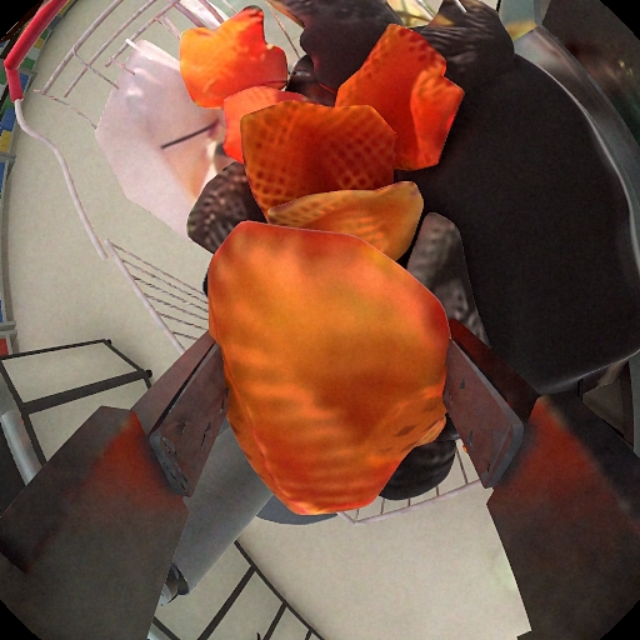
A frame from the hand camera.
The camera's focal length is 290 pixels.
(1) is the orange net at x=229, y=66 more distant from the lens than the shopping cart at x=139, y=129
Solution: No.
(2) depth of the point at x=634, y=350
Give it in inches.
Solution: 5.5 inches.
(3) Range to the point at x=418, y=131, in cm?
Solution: 16.5 centimeters.
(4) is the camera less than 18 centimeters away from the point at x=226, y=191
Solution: No.
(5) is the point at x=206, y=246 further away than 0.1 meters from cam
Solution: Yes.
